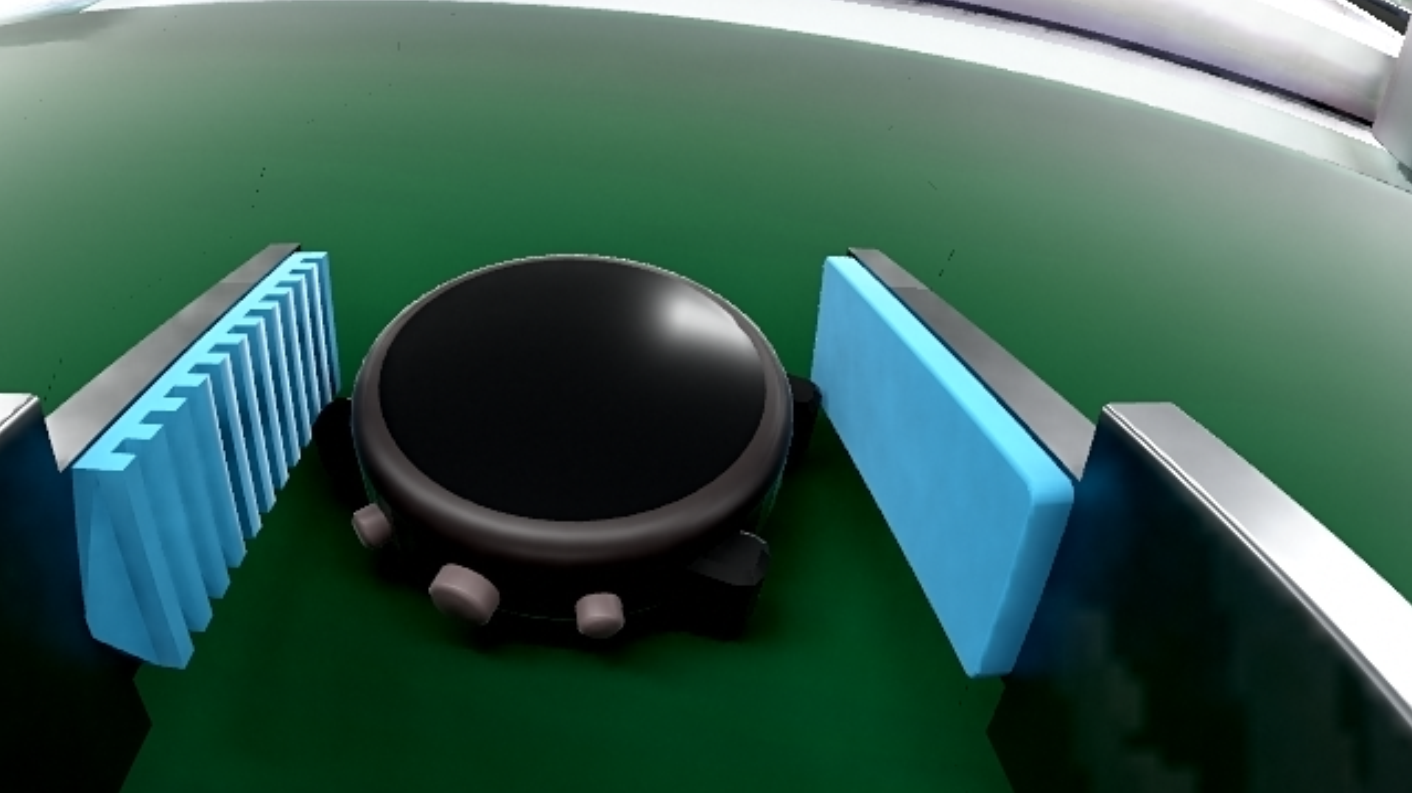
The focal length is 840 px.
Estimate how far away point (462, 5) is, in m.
0.225
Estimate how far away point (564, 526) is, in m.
0.068
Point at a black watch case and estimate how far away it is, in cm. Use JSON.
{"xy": [538, 467], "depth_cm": 7.2}
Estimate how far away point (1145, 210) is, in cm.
14.6
